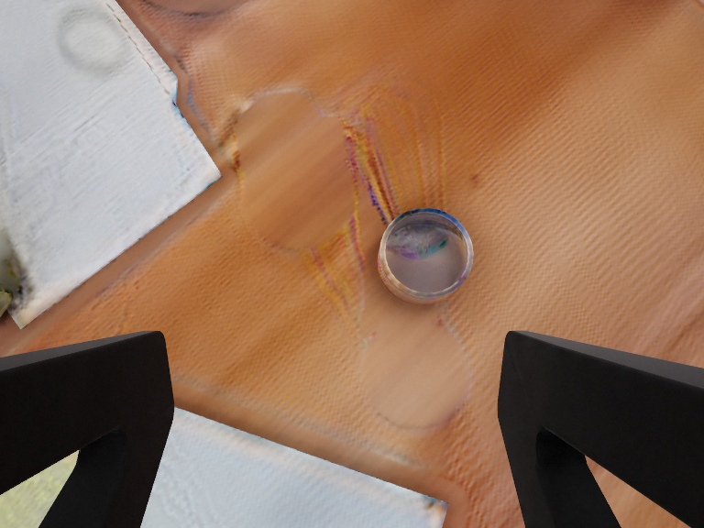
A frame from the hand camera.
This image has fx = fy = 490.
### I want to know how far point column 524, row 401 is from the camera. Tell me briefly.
Close to 6.2 cm.

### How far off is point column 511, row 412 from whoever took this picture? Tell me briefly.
Estimated at 6.7 cm.

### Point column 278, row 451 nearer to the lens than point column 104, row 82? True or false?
True.

